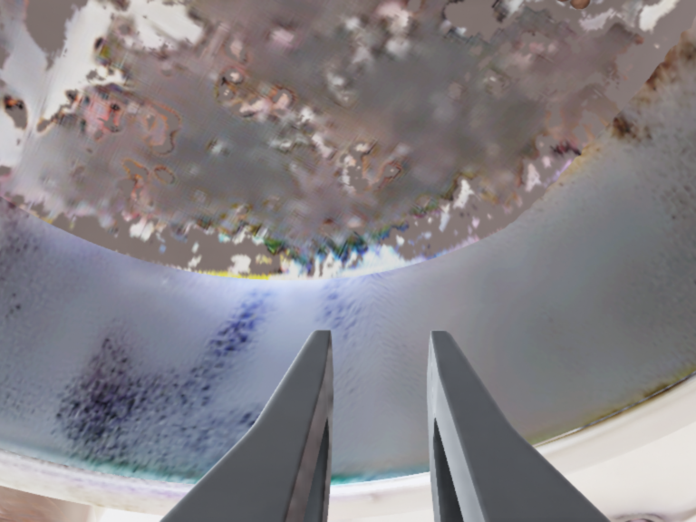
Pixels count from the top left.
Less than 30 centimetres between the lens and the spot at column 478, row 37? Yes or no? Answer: yes
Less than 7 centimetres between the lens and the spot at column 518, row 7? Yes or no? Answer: no
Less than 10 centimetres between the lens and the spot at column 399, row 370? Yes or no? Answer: no
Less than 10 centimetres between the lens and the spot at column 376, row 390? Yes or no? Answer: no
